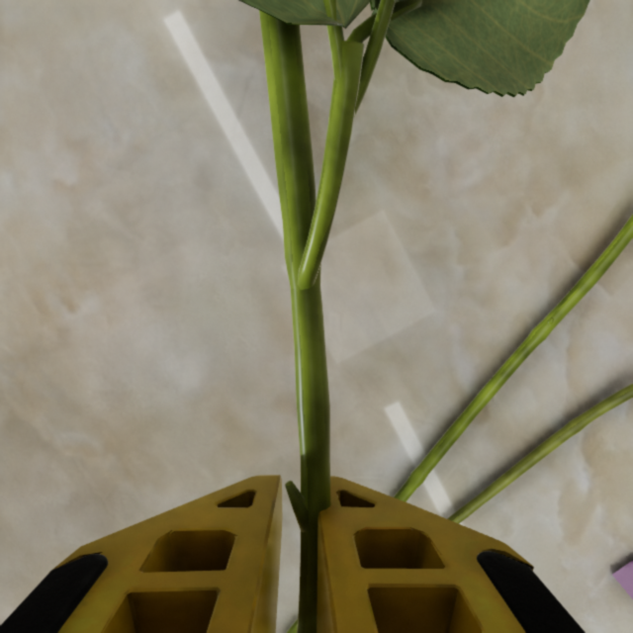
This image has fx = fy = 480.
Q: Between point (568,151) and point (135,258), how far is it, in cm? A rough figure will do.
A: It's about 17 centimeters.
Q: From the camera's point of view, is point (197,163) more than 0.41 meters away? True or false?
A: False.
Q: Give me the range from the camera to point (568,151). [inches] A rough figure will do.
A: Close to 7 inches.
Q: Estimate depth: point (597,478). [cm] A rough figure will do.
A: That's 21 centimeters.
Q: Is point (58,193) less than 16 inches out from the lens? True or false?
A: True.
